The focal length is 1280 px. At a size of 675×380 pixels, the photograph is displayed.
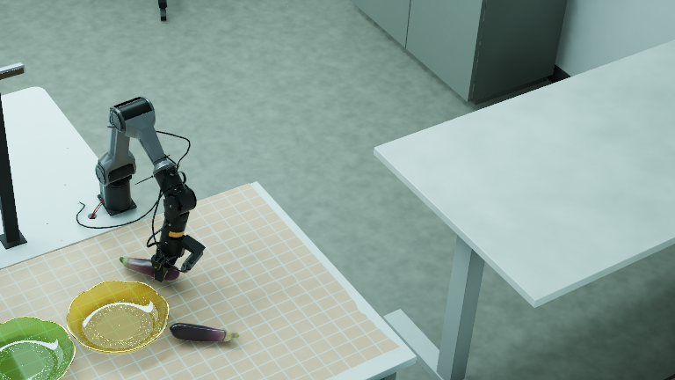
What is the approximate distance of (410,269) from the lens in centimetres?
447.7

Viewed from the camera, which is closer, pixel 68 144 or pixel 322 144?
pixel 68 144

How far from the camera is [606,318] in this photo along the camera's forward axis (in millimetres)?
4341

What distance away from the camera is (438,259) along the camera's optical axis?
4.52m

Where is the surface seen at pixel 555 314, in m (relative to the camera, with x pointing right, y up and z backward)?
(0.739, -0.422, -4.344)

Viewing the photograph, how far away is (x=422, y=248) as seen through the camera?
179.78 inches

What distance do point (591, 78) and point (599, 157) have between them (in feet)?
1.37

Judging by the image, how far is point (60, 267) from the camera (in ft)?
10.83

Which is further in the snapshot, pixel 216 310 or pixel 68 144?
pixel 68 144

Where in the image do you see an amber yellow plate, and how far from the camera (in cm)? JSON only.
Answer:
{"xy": [124, 310], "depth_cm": 318.7}

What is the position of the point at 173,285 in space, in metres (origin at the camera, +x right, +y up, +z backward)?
(-0.419, -0.244, -3.274)

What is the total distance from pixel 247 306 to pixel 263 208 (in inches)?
15.27

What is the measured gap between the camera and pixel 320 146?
499.6cm

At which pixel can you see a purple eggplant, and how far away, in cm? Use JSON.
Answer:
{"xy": [141, 265], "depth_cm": 326.0}

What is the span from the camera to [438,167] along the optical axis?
3.75 meters

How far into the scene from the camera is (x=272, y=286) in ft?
10.80

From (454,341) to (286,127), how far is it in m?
1.49

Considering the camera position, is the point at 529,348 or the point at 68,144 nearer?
the point at 68,144

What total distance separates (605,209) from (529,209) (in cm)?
21.9
